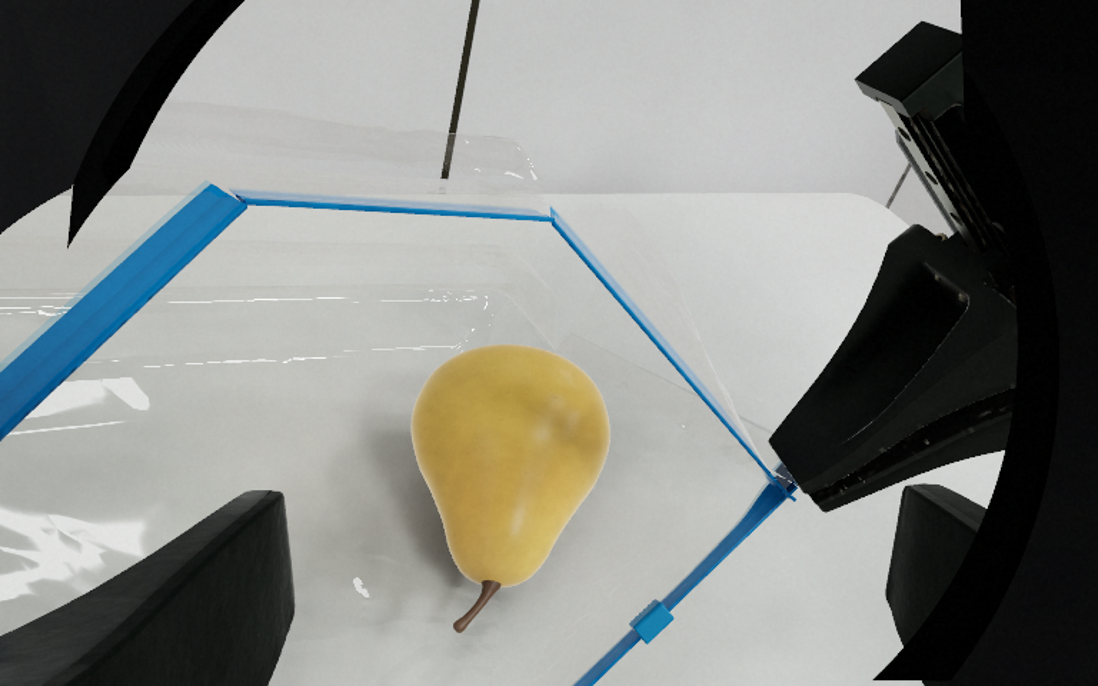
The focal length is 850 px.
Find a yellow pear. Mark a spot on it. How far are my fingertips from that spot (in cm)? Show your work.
Where the fingertips would meet: pixel (592, 538), depth: about 13.2 cm
Yellow pear: pixel (538, 409), depth: about 29.2 cm
Ahead = object depth - fingertip depth = 29.2 - 13.2 = 16.0 cm
Right of the fingertips: about -1.0 cm
Down from the fingertips: about -0.8 cm
Straight-line distance = sqrt(ahead^2 + right^2 + down^2) = sqrt(16.0^2 + (-1.0)^2 + (-0.8)^2) = 16.1 cm
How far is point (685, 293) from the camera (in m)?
0.510
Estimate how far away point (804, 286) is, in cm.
55.1
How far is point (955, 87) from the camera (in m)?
0.181
